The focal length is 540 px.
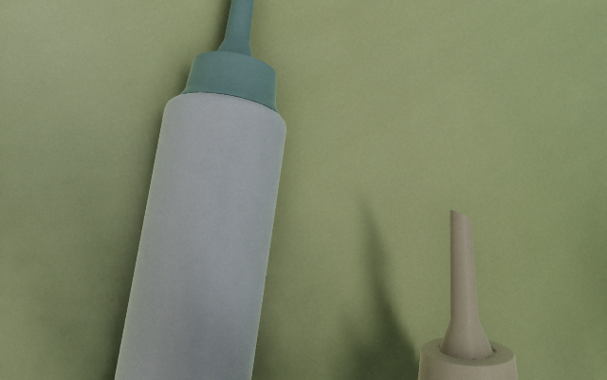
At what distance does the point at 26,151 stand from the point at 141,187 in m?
0.040

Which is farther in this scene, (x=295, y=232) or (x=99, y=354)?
(x=295, y=232)

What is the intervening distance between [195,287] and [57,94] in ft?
0.284

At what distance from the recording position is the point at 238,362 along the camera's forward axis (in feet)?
0.541

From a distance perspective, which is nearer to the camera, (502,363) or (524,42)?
(502,363)

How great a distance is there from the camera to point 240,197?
6.56 inches

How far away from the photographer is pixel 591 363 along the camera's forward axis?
0.281 m

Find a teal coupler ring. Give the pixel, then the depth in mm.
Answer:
(227, 76), 175 mm

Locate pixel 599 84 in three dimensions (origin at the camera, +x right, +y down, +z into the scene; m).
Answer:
(0.158, -0.057, 0.290)

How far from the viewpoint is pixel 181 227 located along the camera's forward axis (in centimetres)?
16.2

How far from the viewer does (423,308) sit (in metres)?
0.242

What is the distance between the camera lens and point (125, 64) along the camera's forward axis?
0.197 meters

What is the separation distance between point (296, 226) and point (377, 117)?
2.39 inches

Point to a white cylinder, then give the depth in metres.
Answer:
[180, 305], 0.158 metres

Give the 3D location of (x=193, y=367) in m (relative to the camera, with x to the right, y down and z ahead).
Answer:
(-0.032, 0.051, 0.156)

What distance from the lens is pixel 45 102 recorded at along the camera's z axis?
0.187 metres

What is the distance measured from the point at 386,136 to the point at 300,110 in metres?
0.042

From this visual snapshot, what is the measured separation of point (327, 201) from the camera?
0.742 ft

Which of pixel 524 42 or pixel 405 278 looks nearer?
pixel 405 278
